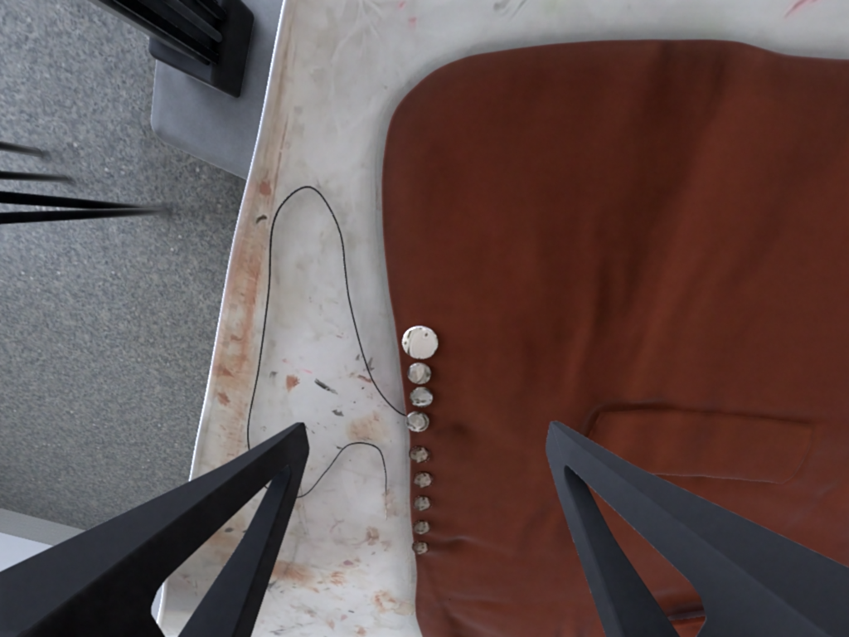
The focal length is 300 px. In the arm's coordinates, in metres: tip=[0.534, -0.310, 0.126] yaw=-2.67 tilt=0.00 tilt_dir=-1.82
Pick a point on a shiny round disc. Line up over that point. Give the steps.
Shiny round disc: pixel (416, 344)
Spot straight below the gripper: (426, 358)
Gap right in the image ≈ -0.005 m
Gap up in the image ≈ 0.009 m
Image right, in the arm's axes = (cos(yaw), sin(yaw)) = (cos(-2.67), sin(-2.67)) = (-0.891, -0.454)
Image up, in the arm's axes = (-sin(yaw), cos(yaw)) = (0.454, -0.891)
Move = gap right * image right + gap up * image up = -0.005 * (-0.891, -0.454) + 0.009 * (0.454, -0.891) = (0.009, -0.006) m
Target = tip + move = (0.534, -0.310) + (0.009, -0.006) = (0.543, -0.316) m
Length of the move = sqrt(0.009^2 + (-0.006)^2) = 0.011 m
Lined up already (within 0.02 m)? 0.011 < 0.02, so yes
